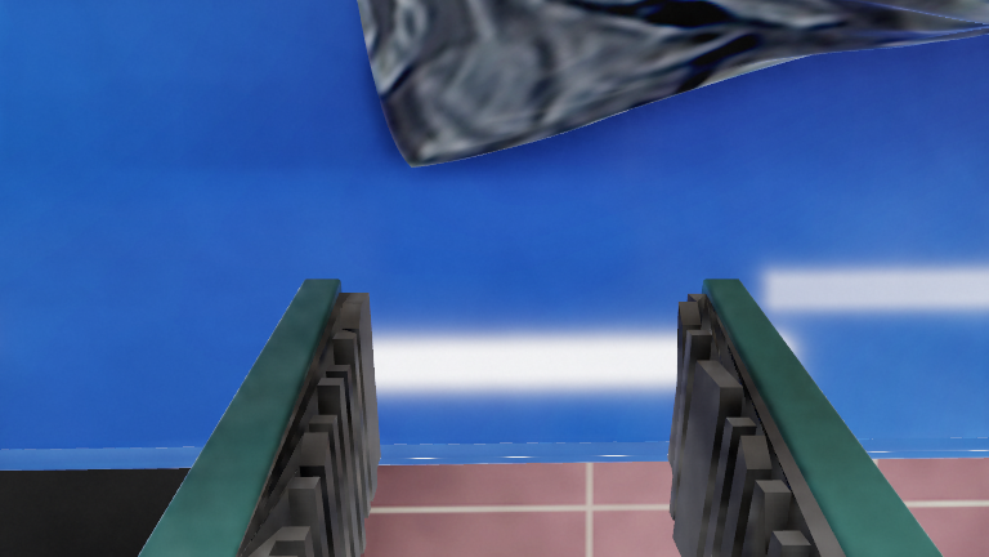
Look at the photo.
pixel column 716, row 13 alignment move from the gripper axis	0.053 meters to the right, 0.021 meters up.
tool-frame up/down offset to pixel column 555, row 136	0.017 meters down.
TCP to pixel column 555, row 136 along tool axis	0.153 meters.
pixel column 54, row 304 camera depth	0.250 meters.
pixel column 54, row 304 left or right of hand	Left.
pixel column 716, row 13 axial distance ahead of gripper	0.133 meters.
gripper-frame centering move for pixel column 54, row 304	0.138 meters to the left, 0.066 meters down.
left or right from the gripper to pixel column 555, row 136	Right.
